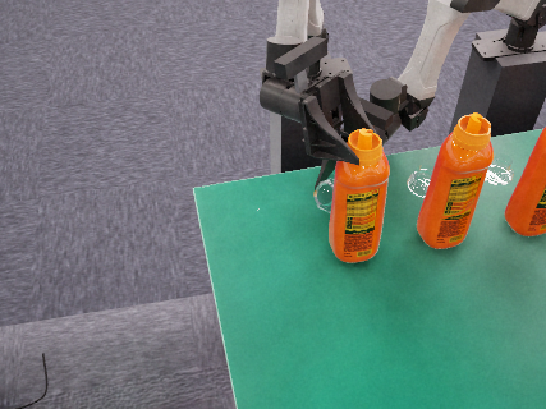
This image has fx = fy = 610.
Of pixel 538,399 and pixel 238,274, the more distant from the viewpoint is pixel 238,274.
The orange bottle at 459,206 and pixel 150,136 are one hundred sixty-five centimetres apart.
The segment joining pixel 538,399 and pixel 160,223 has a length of one hundred forty-six centimetres.
